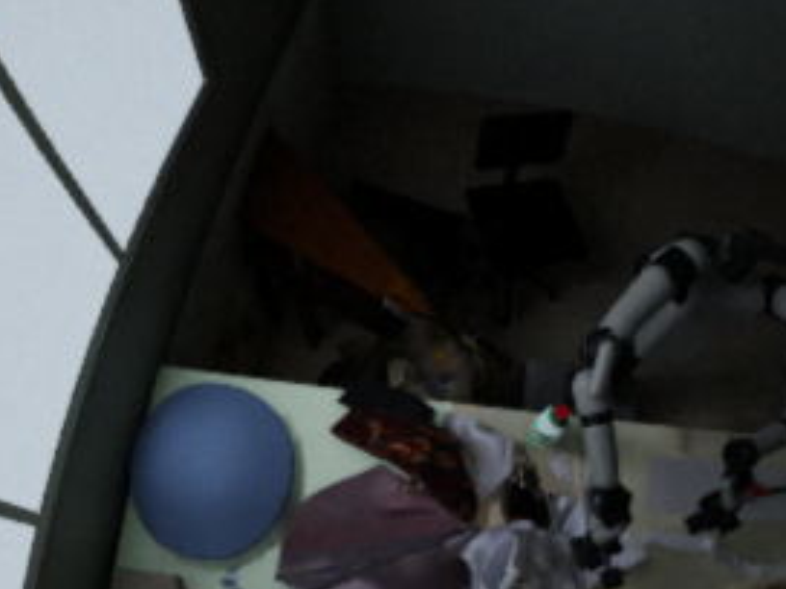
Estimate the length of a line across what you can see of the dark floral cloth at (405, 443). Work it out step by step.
Real span ≈ 35.7 cm
Edges: (352, 407), (476, 491)
Span in pixels = √((476 − 352)² + (491 − 407)²) = 150 px
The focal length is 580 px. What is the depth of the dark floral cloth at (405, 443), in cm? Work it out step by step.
Depth = focal length × real span / span in pixels = 580 × 35.7 / 150 = 138.0 cm
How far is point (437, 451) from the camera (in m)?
1.296
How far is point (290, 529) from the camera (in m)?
1.277
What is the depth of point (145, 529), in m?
1.273
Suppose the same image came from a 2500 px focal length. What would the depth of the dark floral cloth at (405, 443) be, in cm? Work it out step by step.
Depth = focal length × real span / span in pixels = 2500 × 35.7 / 150 = 595.0 cm
